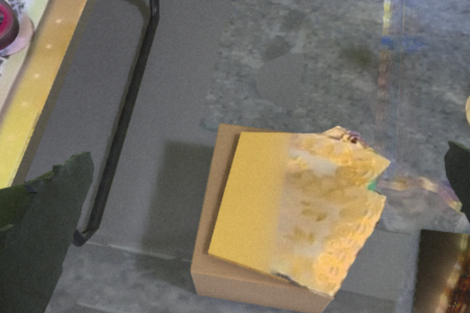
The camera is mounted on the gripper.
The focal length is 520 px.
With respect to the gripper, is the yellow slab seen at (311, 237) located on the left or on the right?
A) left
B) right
B) right
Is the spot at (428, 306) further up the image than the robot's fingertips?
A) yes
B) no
B) no
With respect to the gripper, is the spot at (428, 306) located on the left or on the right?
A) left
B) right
B) right
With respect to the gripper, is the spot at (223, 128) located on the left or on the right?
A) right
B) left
B) left
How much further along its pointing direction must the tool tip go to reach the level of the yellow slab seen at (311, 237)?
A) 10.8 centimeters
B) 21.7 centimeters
B) 21.7 centimeters
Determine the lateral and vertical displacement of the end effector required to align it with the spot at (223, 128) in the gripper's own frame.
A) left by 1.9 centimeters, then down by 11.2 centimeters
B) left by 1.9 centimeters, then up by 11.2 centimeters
A) left by 1.9 centimeters, then down by 11.2 centimeters
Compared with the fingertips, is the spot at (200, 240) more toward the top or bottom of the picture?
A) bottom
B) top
A) bottom
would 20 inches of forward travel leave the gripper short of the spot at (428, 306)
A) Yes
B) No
B) No
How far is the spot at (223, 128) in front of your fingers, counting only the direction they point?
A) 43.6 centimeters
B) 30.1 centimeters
B) 30.1 centimeters
